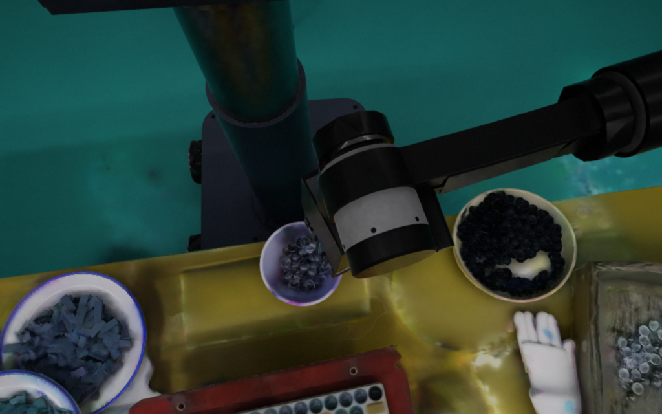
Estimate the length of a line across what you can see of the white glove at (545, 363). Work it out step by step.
Real size ≈ 7.3 cm
Opposite edges: (524, 368), (575, 357)
Size in the image = sqrt((575 - 524)^2 + (368 - 357)^2) = 52 px
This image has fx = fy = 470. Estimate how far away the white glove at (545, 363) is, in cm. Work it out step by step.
Depth = focal length * real size / size in the image = 470 * 7.3 / 52 = 66.0 cm
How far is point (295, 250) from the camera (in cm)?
73.2
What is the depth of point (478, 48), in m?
1.738
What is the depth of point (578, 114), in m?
0.318
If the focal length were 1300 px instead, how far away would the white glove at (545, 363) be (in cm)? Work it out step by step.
Depth = focal length * real size / size in the image = 1300 * 7.3 / 52 = 182.5 cm
